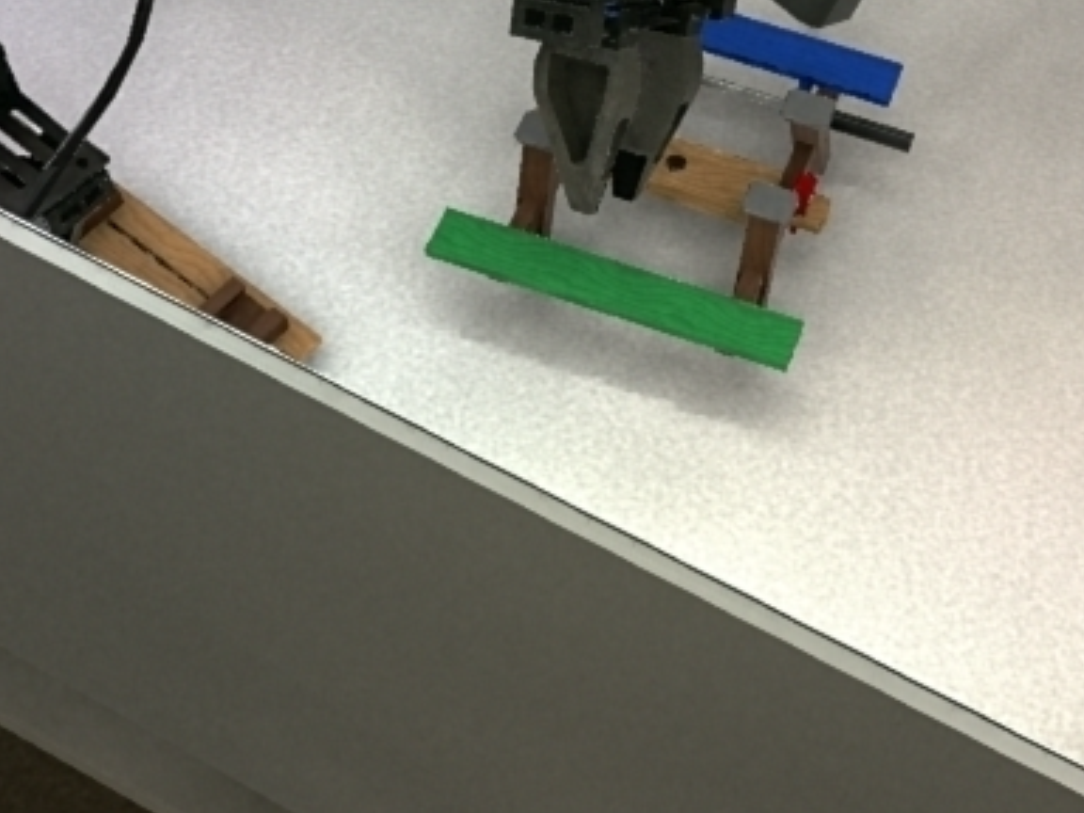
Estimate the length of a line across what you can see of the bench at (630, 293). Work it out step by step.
Real span: about 19.0 cm
Edge pixels: (434, 230), (795, 346)
Span in the image = sqrt((795 - 434)^2 + (346 - 230)^2) = 379 px
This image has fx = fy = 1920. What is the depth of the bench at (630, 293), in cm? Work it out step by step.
Depth = focal length * real span / span in the image = 1920 * 19.0 / 379 = 96.3 cm
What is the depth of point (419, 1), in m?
1.117
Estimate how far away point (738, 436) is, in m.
0.975
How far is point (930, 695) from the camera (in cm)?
42.9
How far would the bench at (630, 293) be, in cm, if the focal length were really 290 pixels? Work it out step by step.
Depth = focal length * real span / span in the image = 290 * 19.0 / 379 = 14.5 cm
